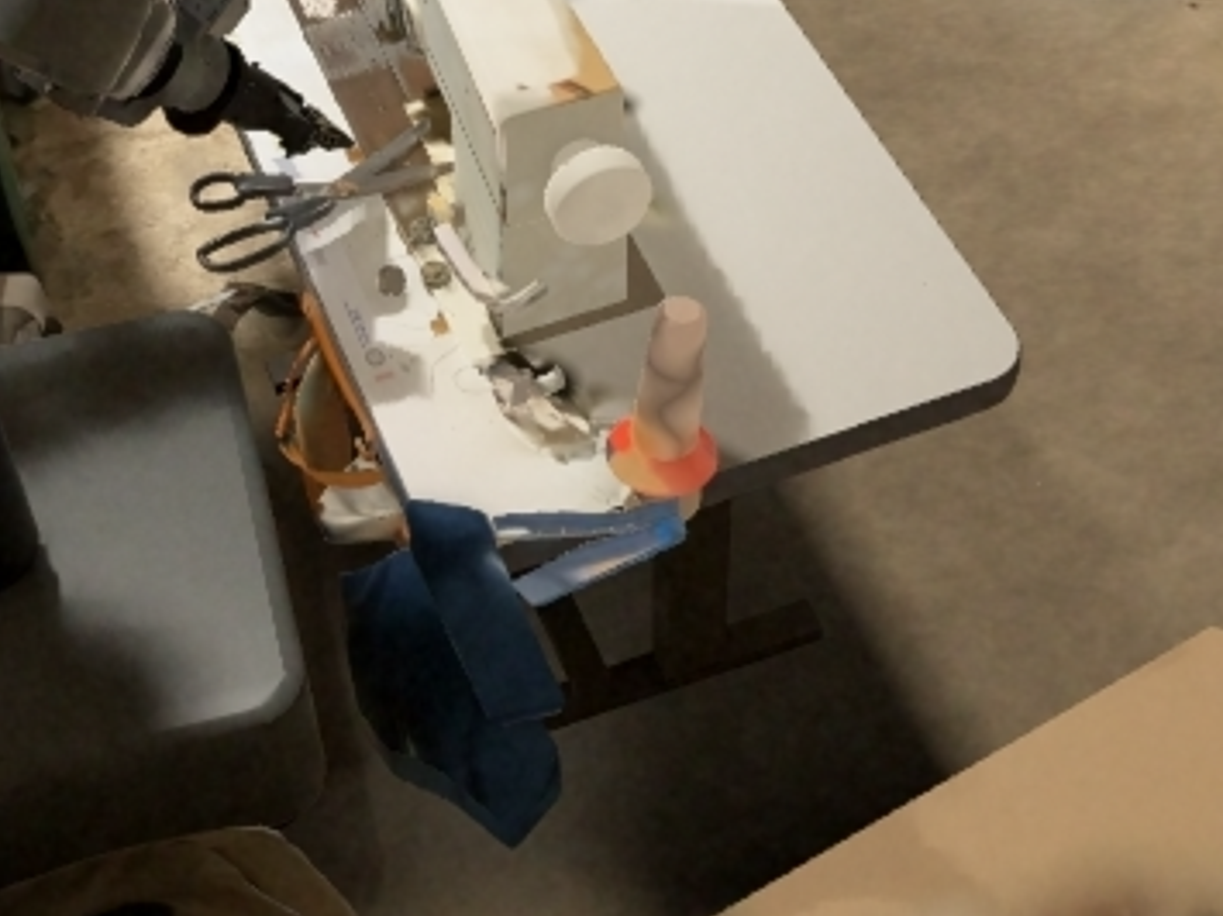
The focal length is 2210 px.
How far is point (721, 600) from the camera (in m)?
2.358
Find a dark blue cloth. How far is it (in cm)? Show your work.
Position in the image: (446, 628)
Opposite edges: (396, 551), (519, 847)
Span in the image = √((519 − 396)² + (847 − 551)²) = 321 px
True span ≈ 25.2 cm
Depth = focal length × true span ÷ span in the image = 2210 × 25.2 ÷ 321 = 173.5 cm
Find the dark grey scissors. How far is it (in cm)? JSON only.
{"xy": [304, 208], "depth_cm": 183.7}
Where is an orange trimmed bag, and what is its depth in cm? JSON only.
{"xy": [360, 483], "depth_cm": 177.8}
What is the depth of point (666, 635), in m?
2.367
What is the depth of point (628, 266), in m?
1.811
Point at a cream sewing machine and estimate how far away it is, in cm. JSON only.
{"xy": [470, 46], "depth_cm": 163.3}
